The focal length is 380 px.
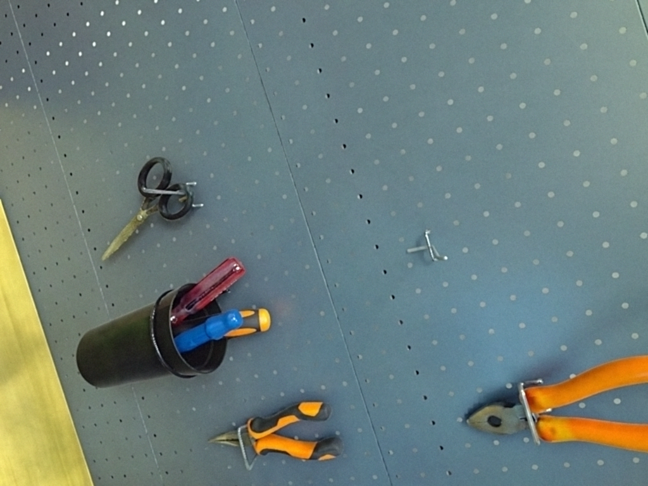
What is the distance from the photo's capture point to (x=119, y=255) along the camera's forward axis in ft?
1.549

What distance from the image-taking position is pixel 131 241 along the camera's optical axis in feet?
1.517

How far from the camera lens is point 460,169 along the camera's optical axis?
0.327 meters

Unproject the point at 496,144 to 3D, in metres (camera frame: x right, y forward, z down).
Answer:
(0.143, 0.315, -0.082)

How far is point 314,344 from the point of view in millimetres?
394

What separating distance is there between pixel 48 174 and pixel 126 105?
0.160 meters

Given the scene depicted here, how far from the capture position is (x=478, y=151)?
1.051ft

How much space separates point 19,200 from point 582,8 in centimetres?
66.7

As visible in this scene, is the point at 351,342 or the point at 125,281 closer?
the point at 351,342

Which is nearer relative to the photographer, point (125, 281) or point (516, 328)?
point (516, 328)

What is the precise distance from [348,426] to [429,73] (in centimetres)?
34.7

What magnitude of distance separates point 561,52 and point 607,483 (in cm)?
35.0

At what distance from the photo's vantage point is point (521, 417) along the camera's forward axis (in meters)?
0.307

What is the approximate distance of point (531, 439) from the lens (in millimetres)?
332

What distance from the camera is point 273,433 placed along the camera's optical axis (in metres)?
0.423

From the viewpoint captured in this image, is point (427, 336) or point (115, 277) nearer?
point (427, 336)

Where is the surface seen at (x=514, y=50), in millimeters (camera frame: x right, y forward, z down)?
(151, 303, -153)
